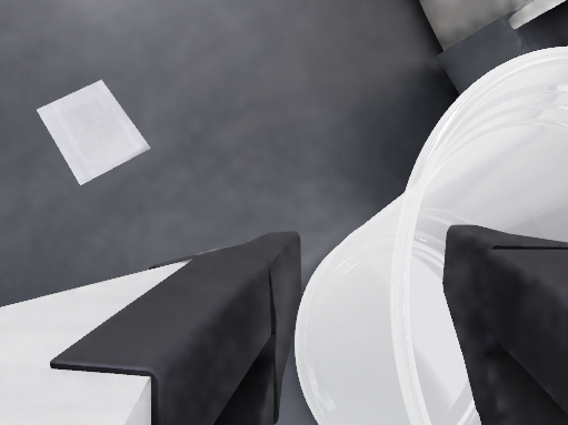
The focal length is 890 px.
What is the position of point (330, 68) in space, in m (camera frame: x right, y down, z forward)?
(0.012, -0.036, 0.218)

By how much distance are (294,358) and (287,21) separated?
81 millimetres

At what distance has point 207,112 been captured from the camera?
0.201 m

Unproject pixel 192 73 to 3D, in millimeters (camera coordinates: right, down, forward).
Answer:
(-21, -32, 201)

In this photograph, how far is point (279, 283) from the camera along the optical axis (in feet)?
0.376

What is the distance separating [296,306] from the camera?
0.430 feet

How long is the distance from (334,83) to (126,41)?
5.2cm

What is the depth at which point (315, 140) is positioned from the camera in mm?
212

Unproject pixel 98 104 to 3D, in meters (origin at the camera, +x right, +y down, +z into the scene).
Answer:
(-0.039, -0.023, 0.190)

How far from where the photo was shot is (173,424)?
0.212 feet

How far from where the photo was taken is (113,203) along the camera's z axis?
18.7 centimetres

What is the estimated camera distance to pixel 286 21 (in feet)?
0.705

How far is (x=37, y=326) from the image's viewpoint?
0.073 m

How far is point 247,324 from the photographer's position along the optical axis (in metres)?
0.093
